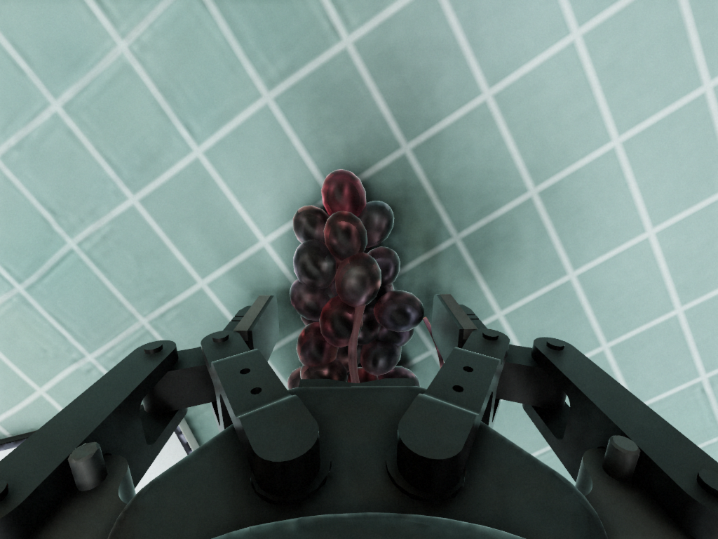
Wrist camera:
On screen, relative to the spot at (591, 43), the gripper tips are lower.
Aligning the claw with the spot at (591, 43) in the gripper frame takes 9.4 centimetres right and 11.2 centimetres up.
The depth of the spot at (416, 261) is 15.7 centimetres.
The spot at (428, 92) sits 10.0 centimetres from the gripper's fingertips.
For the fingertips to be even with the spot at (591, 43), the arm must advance 0.7 centimetres.
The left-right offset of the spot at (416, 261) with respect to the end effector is 2.9 centimetres right.
